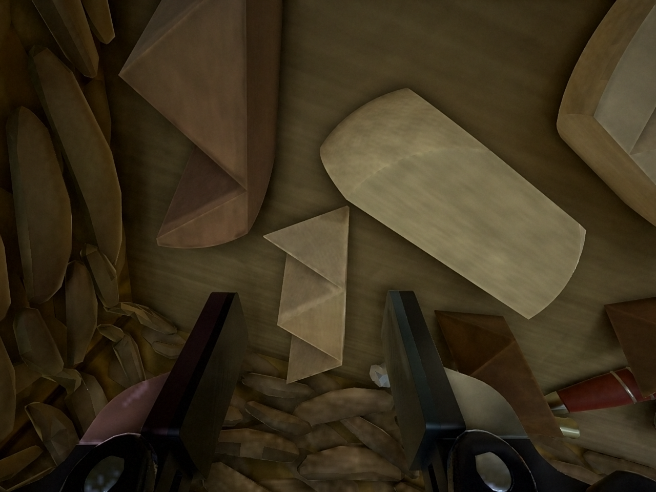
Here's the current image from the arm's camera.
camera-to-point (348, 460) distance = 9.8 cm.
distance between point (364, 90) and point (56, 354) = 10.1 cm.
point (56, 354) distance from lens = 7.0 cm.
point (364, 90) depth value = 6.5 cm.
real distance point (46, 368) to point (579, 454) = 22.1 cm.
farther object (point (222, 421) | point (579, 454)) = Point (579, 454).
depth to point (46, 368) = 6.9 cm.
